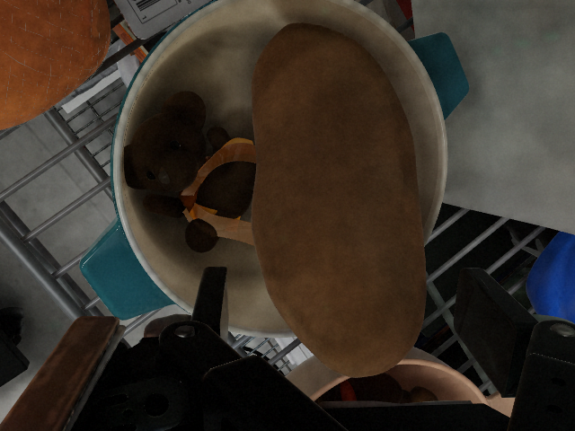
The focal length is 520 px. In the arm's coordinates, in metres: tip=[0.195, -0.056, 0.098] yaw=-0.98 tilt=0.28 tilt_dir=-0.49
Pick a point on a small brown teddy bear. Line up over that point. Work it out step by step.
Small brown teddy bear: pixel (172, 146)
Going straight down, the gripper lands at: (289, 248)
Gap right in the image: about -0.048 m
Gap up in the image: about 0.044 m
Image right, in the arm's axes = (cos(yaw), sin(yaw)) = (cos(-0.98), sin(-0.98)) = (0.557, -0.830)
Image up, in the arm's axes = (-sin(yaw), cos(yaw)) = (0.830, 0.557)
Move = gap right * image right + gap up * image up = -0.048 * (0.557, -0.830) + 0.044 * (0.830, 0.557) = (0.010, 0.064) m
New position = tip + move = (0.195, -0.056) + (0.010, 0.064) = (0.205, 0.008) m
Length of the move = sqrt(0.010^2 + 0.064^2) = 0.065 m
Lined up already (within 0.02 m)? 0.065 >= 0.02, so no
